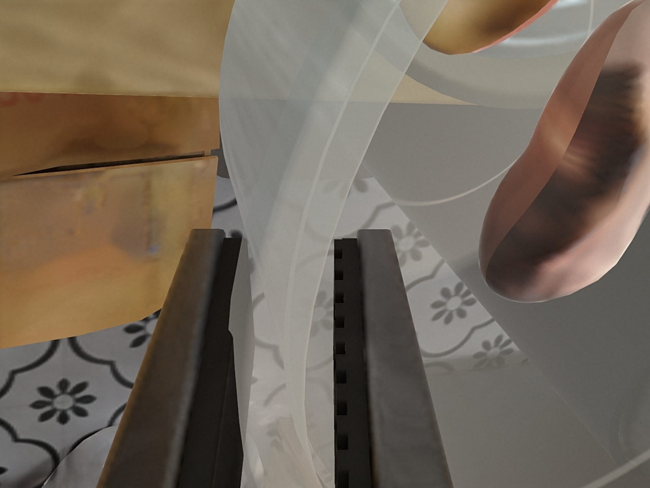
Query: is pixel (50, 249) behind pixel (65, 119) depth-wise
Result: Yes.
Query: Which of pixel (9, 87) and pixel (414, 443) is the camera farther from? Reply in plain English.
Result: Between pixel (9, 87) and pixel (414, 443), the greater distance from the camera belongs to pixel (9, 87).
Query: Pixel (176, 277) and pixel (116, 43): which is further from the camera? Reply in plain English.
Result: Between pixel (176, 277) and pixel (116, 43), the greater distance from the camera belongs to pixel (116, 43).
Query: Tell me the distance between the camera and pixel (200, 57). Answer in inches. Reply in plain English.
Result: The photo places pixel (200, 57) at a depth of 10.7 inches.
